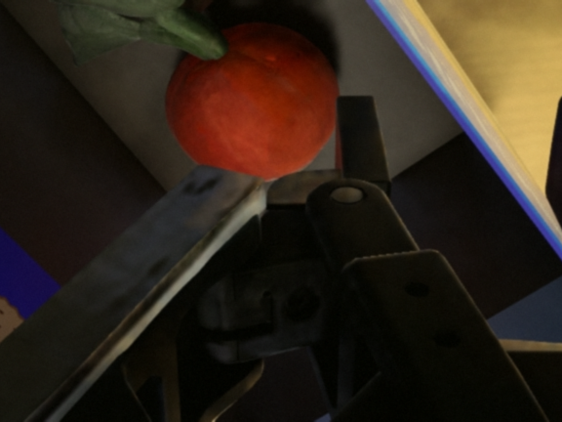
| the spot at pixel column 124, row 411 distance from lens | 8.9 centimetres. |
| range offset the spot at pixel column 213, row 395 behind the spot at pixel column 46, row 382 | 3.8 centimetres. |
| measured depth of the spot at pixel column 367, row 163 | 14.1 centimetres. |
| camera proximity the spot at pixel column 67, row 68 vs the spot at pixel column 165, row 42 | The spot at pixel column 165, row 42. |
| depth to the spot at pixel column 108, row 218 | 39.6 centimetres. |
